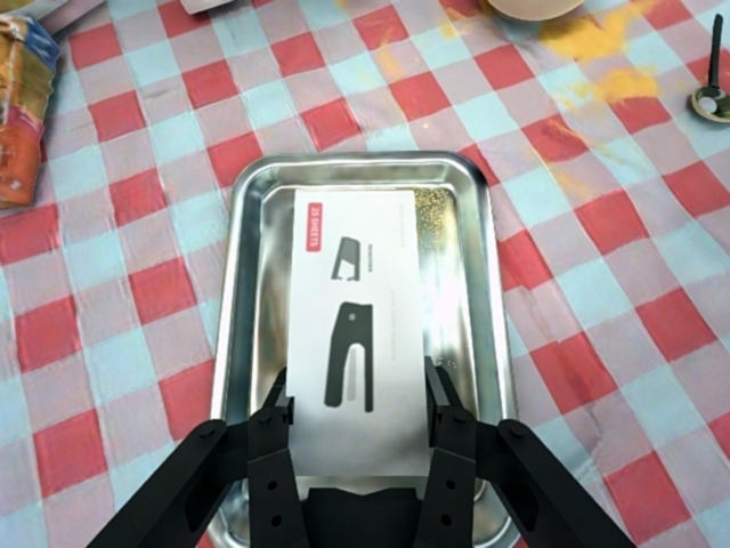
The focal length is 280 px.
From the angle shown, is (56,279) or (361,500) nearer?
(361,500)

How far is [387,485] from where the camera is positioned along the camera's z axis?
0.17 meters

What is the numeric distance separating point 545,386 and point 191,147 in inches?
12.42

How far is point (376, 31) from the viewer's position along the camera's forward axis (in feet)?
0.81

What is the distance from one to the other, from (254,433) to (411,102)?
0.25 m

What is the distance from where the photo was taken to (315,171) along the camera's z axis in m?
0.20

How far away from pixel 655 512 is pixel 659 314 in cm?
12.2

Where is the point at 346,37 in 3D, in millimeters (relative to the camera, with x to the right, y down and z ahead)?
(-17, -212, 246)

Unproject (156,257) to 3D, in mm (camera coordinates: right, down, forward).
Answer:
(-151, -12, 200)

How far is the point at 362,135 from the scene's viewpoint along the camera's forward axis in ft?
0.72

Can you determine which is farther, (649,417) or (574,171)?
(574,171)

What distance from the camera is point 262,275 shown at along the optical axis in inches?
7.72

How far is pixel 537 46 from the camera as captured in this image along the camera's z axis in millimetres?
242

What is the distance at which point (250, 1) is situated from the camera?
25.0 cm

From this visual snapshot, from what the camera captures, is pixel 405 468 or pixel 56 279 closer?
pixel 405 468

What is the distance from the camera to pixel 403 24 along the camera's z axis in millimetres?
248

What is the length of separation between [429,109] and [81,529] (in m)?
0.37
